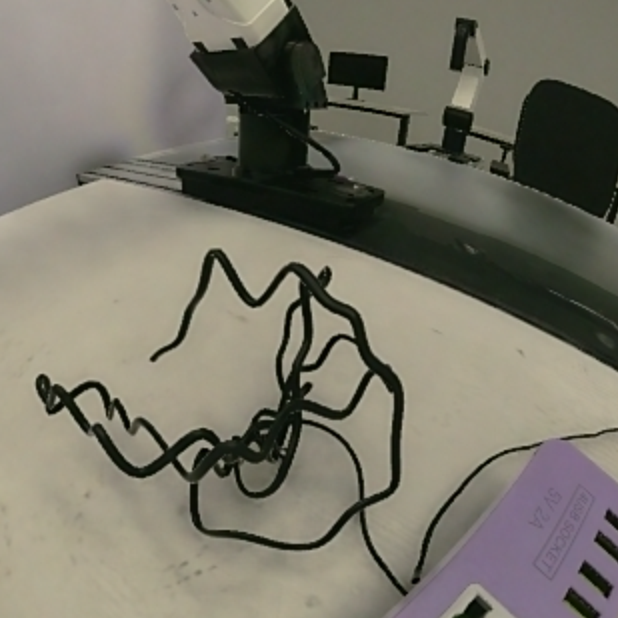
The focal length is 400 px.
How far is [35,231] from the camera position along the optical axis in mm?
287

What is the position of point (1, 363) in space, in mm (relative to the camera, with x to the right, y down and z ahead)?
(-150, 22, 151)

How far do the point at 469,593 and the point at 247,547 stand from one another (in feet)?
0.21

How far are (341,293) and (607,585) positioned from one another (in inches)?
7.52

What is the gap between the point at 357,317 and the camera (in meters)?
0.07

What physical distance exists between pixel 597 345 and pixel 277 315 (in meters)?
0.21

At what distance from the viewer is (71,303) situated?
197 mm

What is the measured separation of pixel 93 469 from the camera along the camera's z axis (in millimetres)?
114

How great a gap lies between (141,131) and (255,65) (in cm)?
37.4

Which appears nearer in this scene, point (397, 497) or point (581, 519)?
point (581, 519)

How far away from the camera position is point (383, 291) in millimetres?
236

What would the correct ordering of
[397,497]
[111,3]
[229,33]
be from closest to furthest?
[397,497], [229,33], [111,3]

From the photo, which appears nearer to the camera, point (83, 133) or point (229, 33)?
point (229, 33)

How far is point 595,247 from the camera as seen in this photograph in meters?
0.41

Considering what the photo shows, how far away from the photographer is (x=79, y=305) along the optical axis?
19.6 centimetres

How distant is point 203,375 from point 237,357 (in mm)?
18

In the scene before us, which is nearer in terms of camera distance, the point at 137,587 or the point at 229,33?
the point at 137,587

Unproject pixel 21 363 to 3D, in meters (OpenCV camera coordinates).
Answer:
(-0.137, 0.022, 0.153)

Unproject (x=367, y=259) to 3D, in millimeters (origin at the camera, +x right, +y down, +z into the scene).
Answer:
(40, -35, 271)

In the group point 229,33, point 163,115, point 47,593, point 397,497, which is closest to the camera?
point 47,593

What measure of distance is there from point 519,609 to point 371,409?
0.325 feet

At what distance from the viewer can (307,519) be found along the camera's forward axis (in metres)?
0.11

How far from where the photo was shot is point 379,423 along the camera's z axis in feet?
0.49
